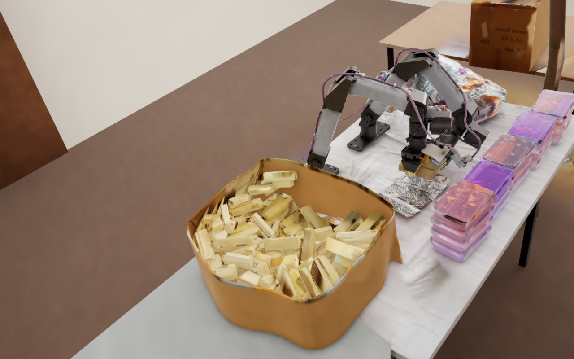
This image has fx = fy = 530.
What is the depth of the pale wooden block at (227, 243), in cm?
150.8
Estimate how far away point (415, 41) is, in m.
2.82
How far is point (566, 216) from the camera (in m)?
2.57
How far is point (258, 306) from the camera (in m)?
1.38
